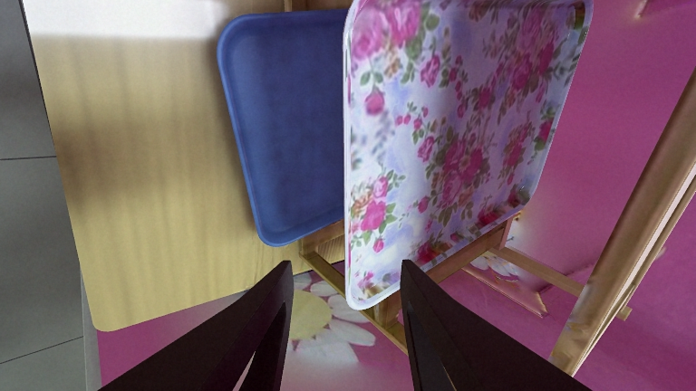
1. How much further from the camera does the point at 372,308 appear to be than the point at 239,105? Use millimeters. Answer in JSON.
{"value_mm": 63}
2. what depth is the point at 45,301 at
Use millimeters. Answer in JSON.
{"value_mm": 916}
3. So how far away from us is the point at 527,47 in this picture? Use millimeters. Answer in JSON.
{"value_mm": 270}
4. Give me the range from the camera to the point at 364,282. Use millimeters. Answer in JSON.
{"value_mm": 257}
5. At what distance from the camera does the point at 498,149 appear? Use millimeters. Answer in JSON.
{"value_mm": 311}
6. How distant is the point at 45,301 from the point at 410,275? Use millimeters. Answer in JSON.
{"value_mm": 1243}
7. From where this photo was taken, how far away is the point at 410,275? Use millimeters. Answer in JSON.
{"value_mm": 98}
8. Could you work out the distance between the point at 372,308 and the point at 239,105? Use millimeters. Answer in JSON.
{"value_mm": 243}
